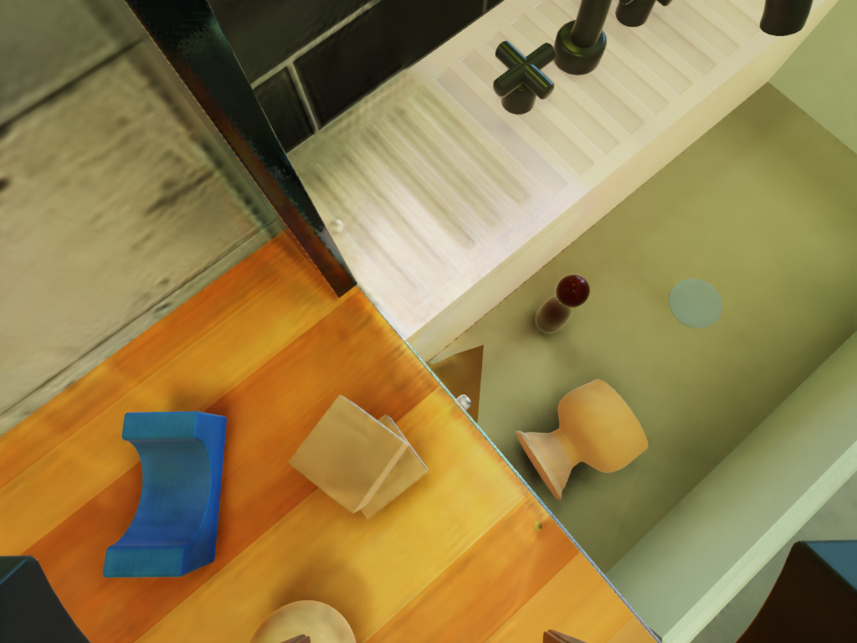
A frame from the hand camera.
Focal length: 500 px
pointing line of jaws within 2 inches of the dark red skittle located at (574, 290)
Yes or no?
no
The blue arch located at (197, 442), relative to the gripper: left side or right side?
Left, I think.
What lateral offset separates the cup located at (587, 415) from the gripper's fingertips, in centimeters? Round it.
Roughly 9 centimeters to the right for the cup located at (587, 415).
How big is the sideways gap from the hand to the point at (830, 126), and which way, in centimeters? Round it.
29 centimeters to the right.
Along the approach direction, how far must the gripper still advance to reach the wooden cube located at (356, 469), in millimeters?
45 millimeters along the approach axis.
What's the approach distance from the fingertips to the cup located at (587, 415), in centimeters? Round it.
Looks like 13 centimeters.
